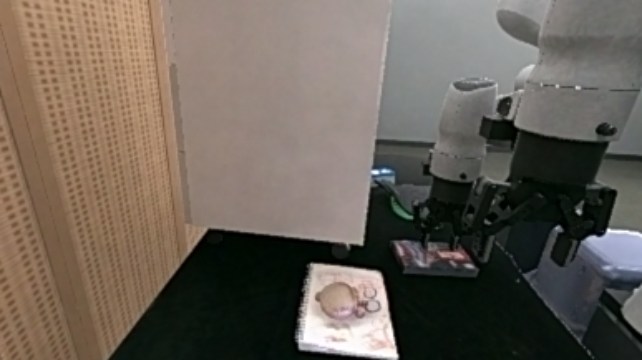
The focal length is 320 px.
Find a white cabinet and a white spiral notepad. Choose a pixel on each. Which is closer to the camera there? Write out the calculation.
White cabinet: pixel (262, 160), depth: about 63.4 cm
White spiral notepad: pixel (360, 332), depth: about 50.7 cm
Compare the depths: 50.7 < 63.4
Closer: white spiral notepad
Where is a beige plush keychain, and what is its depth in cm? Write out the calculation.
Pixel: (332, 294)
Opposite edges: (316, 301), (378, 301)
Size in the image = 378 - 316 = 62 px
Actual size: about 10.7 cm
Depth = focal length * actual size / size in the image = 320 * 10.7 / 62 = 55.2 cm
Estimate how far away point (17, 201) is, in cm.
58.9
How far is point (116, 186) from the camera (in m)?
0.880
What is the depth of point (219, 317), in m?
0.540
